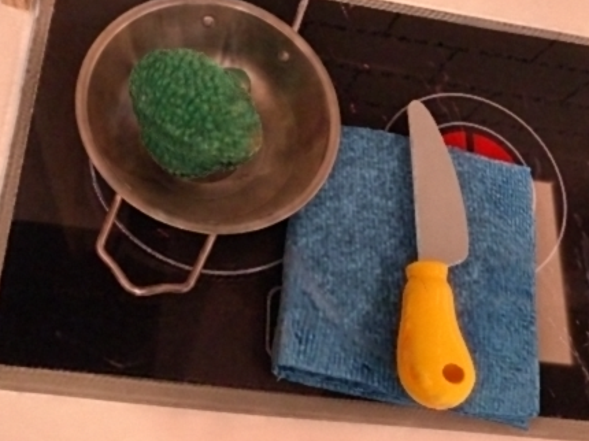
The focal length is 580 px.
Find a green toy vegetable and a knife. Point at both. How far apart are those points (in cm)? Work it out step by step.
Green toy vegetable: pixel (192, 97), depth ≈ 19.3 cm
Knife: pixel (436, 337), depth ≈ 20.2 cm
Offset across the image ≈ 11.8 cm
Depth offset = 20.2 - 19.3 = 0.9 cm
Total distance = √(offset across the image² + depth offset²) = √(11.8² + 0.9²) = 11.8 cm
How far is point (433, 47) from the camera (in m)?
0.27
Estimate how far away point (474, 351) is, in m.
0.22
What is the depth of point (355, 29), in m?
0.27
